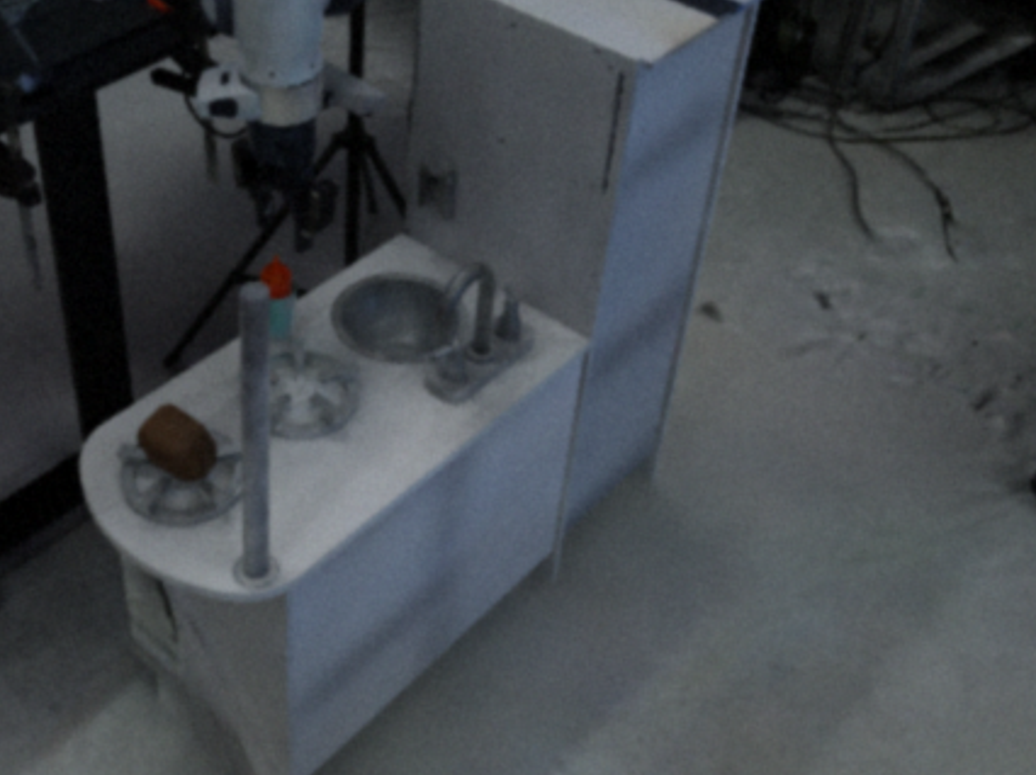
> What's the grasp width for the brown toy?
About 0.09 metres.
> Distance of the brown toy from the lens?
About 1.36 metres.
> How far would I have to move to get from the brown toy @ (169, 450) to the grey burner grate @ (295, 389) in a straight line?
About 0.21 metres.
